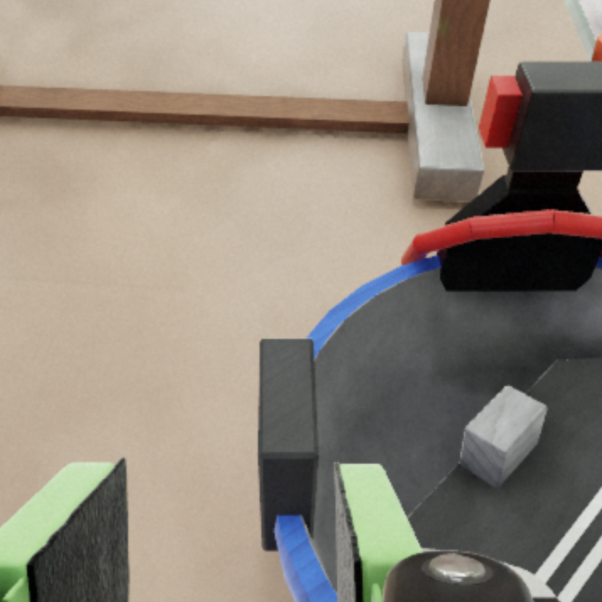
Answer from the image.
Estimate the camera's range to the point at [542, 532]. I'd estimate 185 millimeters.
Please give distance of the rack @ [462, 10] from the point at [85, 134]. About 221 millimeters.
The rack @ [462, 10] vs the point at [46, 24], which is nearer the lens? Closer: the rack @ [462, 10]
